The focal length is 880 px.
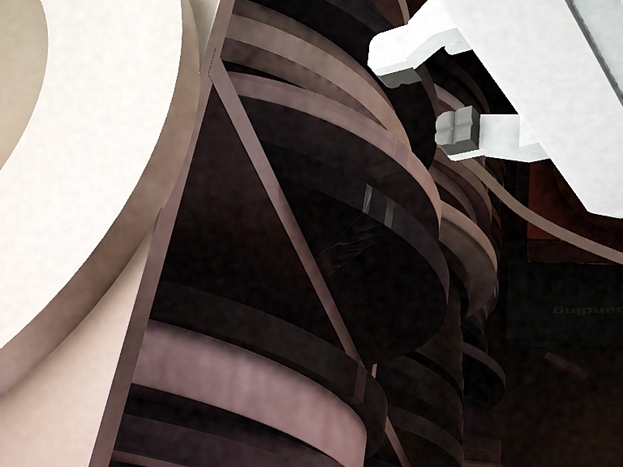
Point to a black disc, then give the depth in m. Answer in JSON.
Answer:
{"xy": [285, 339], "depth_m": 0.565}

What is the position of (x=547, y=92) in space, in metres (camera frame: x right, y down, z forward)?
(0.089, -0.053, 0.331)

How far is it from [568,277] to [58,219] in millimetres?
1772

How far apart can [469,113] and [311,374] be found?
24.9 cm

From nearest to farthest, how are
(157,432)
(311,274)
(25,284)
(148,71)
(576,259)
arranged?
(25,284)
(148,71)
(157,432)
(311,274)
(576,259)

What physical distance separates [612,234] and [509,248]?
1.137 feet

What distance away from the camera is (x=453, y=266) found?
117.7 cm

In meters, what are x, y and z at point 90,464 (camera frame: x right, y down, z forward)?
(-0.090, 0.094, 0.357)

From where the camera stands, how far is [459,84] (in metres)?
1.297

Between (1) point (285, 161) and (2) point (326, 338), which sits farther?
(2) point (326, 338)

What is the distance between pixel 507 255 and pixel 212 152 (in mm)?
1691

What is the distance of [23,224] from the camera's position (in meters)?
0.394

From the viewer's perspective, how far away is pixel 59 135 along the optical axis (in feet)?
1.365

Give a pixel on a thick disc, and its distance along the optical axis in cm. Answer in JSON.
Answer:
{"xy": [265, 399], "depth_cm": 55.6}

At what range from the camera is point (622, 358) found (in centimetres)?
193.8

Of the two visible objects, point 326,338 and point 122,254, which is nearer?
point 122,254

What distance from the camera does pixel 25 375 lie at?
0.384m

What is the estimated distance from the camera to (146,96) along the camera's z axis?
16.37 inches

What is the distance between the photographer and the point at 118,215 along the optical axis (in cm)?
38.4
